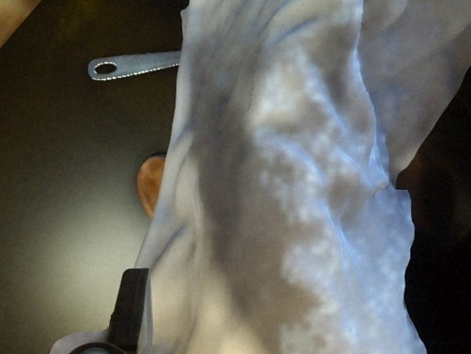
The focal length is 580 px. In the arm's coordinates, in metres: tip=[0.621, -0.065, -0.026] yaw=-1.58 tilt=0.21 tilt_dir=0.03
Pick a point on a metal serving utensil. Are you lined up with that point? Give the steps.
Metal serving utensil: pixel (124, 63)
Spot straight below the gripper: (291, 252)
Offset right in the picture ≈ -0.089 m
Offset up in the picture ≈ 0.096 m
Picture right, in the arm's axes = (cos(yaw), sin(yaw)) = (cos(-1.58), sin(-1.58)) = (-0.009, -1.000)
Picture up, in the arm's axes = (-sin(yaw), cos(yaw)) = (1.000, -0.009)
Move = offset right × picture right + offset up × picture up = -0.089 × (-0.009, -1.000) + 0.096 × (1.000, -0.009) = (0.097, 0.088) m
Target = tip + move = (0.621, -0.065) + (0.097, 0.088) = (0.718, 0.023) m
Length of the move = √(0.097² + 0.088²) = 0.131 m
Lined up (within 0.02 m)? 0.131 ≥ 0.02, so no
